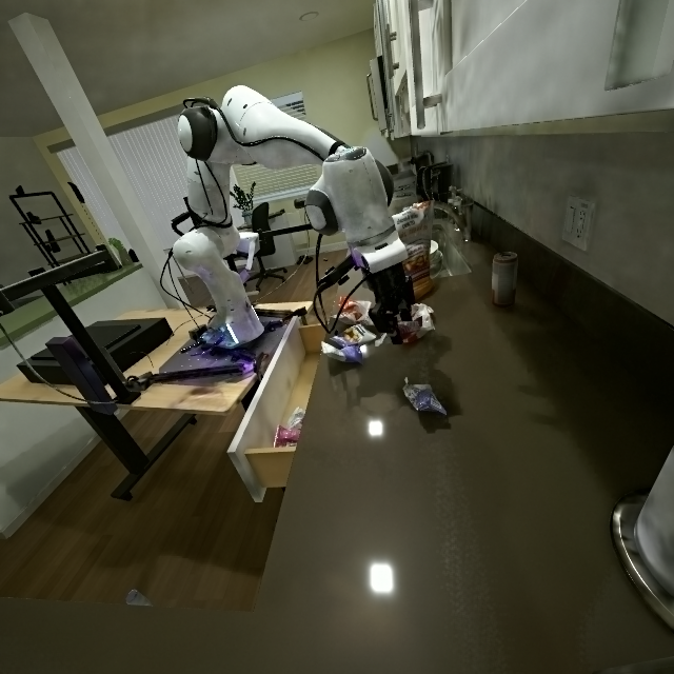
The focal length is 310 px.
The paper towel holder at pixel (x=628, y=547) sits 13.8 inches from the camera.
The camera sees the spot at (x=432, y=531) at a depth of 16.5 inches.
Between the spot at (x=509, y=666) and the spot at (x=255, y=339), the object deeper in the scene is the spot at (x=255, y=339).
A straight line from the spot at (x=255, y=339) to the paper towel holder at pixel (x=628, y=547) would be 39.6 inches long.
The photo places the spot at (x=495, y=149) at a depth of 45.3 inches.
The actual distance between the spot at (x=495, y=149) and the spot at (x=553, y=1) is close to 48.7 inches.
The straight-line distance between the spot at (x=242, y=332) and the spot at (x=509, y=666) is 38.6 inches.
